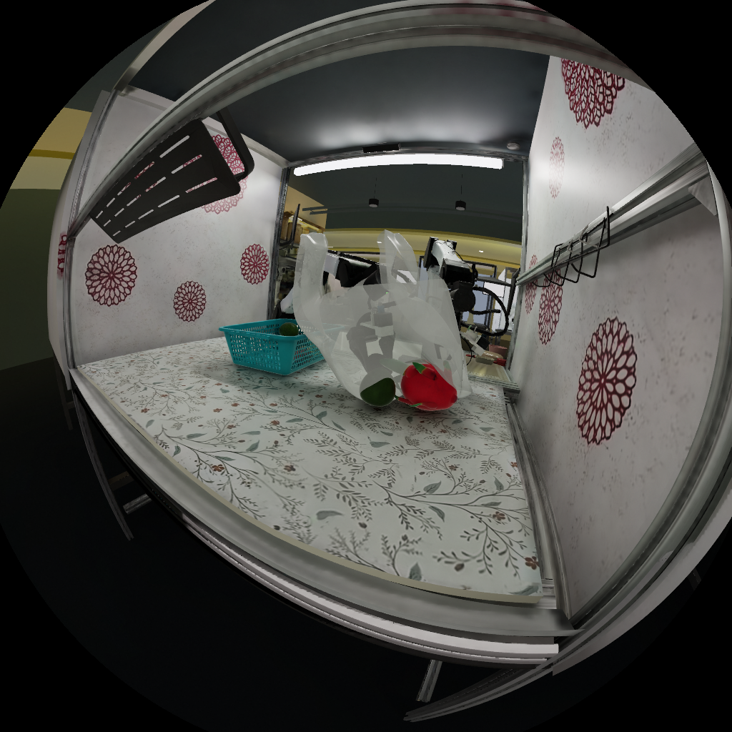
Q: So is the white plastic bag @ (375, 319) further from the camera than 0.2 m, would you say?
A) Yes
B) No
A: A
Q: How far away does the round green avocado @ (387, 391) sit from the point where this was shot?
A) 0.52 m
B) 0.73 m
A: A
Q: i need the depth for the red dragon fruit @ (439, 394)
A) 0.13 m
B) 0.97 m
C) 0.26 m
D) 0.50 m
A: D
Q: Estimate how far the red dragon fruit @ (439, 394) lies from the white plastic bag @ (375, 319) in the physical scene.
A) 0.19 m
B) 0.35 m
C) 0.67 m
D) 0.10 m
A: A
Q: Length of the straight line joining the turquoise plastic basket @ (283, 366) and the round green avocado @ (387, 391)?
A) 0.17 m
B) 0.28 m
A: B
